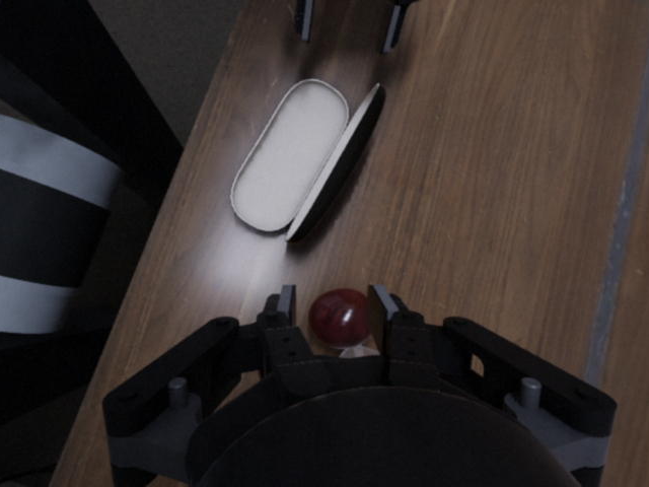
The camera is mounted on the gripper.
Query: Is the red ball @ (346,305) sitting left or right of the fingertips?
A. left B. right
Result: B
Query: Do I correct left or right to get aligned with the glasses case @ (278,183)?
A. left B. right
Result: A
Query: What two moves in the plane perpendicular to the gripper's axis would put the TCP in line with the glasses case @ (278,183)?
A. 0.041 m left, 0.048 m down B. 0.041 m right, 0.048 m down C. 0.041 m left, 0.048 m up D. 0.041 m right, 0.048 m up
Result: C
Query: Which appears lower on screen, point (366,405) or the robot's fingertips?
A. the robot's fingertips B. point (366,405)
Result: B
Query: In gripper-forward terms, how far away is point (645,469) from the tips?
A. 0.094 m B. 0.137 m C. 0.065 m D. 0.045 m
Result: B
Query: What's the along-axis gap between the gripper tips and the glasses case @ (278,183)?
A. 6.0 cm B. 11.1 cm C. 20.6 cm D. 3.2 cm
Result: C
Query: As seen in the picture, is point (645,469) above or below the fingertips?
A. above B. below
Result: B
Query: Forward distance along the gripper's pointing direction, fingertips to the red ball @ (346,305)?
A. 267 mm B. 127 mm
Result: B
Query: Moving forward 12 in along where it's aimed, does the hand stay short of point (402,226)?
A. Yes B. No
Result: B
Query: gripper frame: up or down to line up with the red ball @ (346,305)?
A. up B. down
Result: B
